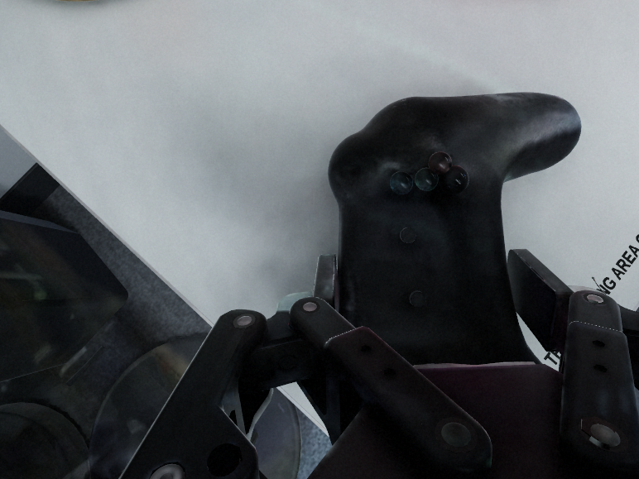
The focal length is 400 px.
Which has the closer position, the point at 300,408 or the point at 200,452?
the point at 200,452

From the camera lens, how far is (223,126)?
0.212 metres

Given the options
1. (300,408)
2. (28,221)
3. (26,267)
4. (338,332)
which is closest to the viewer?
(338,332)

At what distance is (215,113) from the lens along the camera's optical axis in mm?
213

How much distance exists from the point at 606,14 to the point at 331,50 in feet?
0.510

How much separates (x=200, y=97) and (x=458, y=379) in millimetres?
190

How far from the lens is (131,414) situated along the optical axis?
2.915 ft

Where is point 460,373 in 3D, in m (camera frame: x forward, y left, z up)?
(0.094, -0.033, -0.031)

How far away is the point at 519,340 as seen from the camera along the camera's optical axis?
0.144 m

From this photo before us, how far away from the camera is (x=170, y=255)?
20.6 centimetres

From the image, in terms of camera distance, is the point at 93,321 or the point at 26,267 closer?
the point at 26,267

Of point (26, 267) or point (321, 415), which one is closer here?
point (321, 415)

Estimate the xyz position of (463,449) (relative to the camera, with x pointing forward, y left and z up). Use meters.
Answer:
(0.068, -0.024, -0.034)

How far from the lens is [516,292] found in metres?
0.151

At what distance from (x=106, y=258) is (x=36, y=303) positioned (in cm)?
30.8

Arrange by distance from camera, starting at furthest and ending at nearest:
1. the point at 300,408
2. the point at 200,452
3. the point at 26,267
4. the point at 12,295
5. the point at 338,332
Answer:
1. the point at 26,267
2. the point at 12,295
3. the point at 300,408
4. the point at 338,332
5. the point at 200,452

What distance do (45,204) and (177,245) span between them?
0.977 m

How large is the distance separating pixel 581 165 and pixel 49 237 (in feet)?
3.043

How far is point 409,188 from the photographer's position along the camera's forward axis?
5.83 inches

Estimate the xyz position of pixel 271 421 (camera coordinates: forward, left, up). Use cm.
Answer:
(87.3, 9.7, -37.8)

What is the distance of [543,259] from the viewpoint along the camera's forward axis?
196 mm

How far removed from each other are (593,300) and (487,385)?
0.049 metres

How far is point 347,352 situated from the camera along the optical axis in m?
0.093
